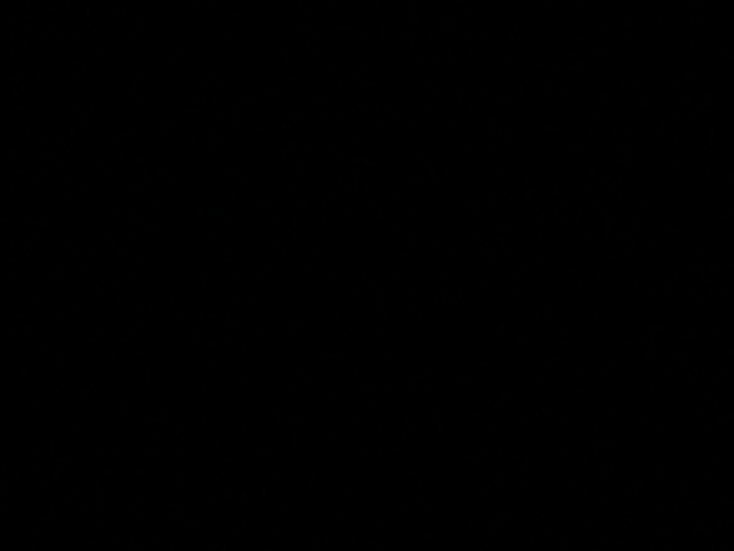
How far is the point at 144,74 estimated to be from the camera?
1382mm

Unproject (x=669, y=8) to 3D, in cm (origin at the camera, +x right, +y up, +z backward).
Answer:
(18.8, 16.7, -149.5)

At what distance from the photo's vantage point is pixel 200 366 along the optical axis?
148.6cm

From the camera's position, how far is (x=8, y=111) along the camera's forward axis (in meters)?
1.361

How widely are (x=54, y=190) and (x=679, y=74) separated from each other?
0.408 metres

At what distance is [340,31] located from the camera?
141.7cm

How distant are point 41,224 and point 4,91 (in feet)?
0.290

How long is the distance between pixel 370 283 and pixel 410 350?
0.061 metres

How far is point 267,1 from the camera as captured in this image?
1.390 metres

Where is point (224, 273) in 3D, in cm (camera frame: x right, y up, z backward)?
(-8.7, 0.1, -146.2)

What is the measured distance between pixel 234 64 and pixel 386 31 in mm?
96

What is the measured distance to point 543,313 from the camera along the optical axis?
1565 mm

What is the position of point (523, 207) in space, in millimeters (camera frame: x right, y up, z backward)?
(99, 43, -1521)

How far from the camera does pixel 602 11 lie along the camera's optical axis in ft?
4.849

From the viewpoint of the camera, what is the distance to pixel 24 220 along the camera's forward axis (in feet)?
4.579

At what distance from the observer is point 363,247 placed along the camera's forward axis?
4.890 feet

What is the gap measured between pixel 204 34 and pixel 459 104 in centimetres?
17.7

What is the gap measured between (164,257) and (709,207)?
1.228 ft
